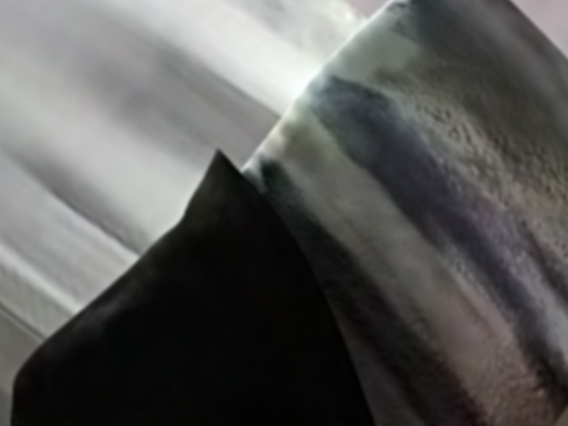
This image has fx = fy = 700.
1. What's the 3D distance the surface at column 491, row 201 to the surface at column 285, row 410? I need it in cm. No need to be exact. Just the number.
11
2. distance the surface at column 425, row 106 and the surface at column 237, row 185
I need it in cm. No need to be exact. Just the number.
8
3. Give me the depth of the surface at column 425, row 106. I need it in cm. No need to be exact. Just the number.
26
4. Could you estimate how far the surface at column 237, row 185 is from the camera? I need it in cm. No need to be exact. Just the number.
25
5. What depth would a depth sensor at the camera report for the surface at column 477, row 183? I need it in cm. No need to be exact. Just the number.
25
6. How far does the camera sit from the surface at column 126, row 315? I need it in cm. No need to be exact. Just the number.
26
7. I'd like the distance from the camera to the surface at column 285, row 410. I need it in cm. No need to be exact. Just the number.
22
